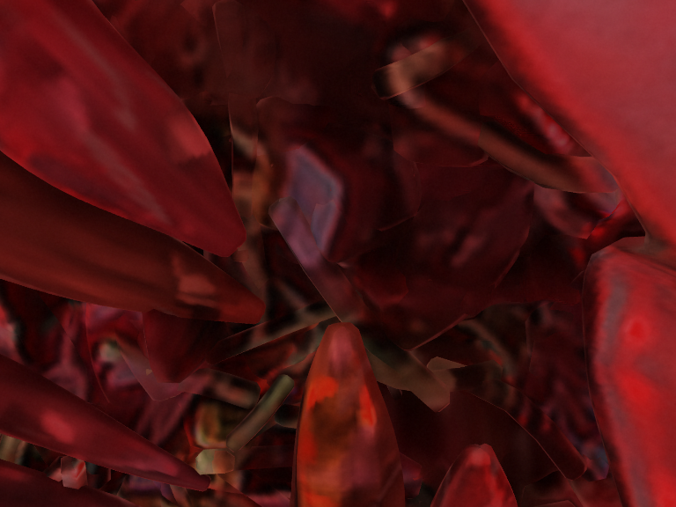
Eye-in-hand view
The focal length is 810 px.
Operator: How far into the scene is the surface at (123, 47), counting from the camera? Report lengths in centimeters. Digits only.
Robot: 11.5
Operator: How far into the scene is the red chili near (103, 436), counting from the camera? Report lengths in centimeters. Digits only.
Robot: 15.5
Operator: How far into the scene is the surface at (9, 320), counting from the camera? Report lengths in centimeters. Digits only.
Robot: 15.2
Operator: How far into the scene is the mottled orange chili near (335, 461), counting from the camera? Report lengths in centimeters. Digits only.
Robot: 13.5
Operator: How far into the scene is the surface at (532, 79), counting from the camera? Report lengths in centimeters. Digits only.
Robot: 9.4
